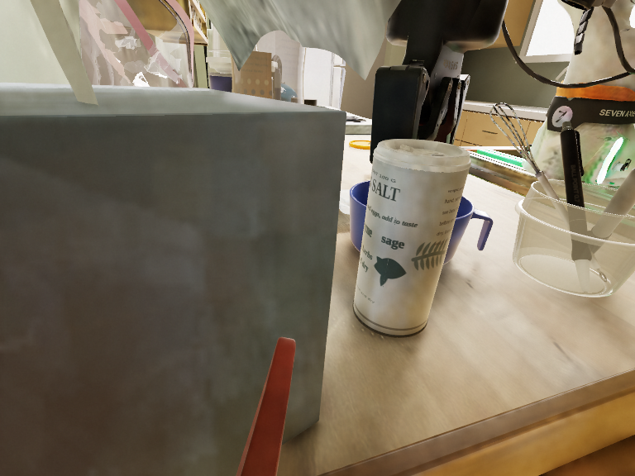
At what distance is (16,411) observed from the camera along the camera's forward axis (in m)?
0.06

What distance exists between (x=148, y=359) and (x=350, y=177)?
45.4 centimetres

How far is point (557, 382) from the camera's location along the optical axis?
16.6 cm

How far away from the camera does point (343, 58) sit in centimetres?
8.2

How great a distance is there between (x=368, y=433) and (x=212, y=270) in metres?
0.11

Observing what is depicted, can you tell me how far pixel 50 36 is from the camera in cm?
6.2

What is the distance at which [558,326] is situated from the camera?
206mm

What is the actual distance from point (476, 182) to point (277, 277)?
1.690 ft

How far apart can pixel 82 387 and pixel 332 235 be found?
0.07 metres

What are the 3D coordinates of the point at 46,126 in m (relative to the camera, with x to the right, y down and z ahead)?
(-0.043, -0.018, 0.048)

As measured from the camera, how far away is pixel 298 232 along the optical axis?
0.09 meters

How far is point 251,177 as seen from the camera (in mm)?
73

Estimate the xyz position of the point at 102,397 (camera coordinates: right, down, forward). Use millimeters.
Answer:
(-51, 38, 73)

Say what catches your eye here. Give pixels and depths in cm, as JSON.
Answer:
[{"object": "black pen", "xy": [574, 190], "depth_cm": 25.3}, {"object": "small metal whisk", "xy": [546, 184], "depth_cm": 26.1}, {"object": "red tapered bar", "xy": [264, 461], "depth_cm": 3.1}, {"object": "white canister", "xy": [409, 244], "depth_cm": 16.0}]

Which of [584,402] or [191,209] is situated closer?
[191,209]

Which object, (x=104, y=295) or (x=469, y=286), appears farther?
(x=469, y=286)

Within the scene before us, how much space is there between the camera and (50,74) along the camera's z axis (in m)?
0.22

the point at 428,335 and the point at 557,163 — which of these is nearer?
the point at 428,335
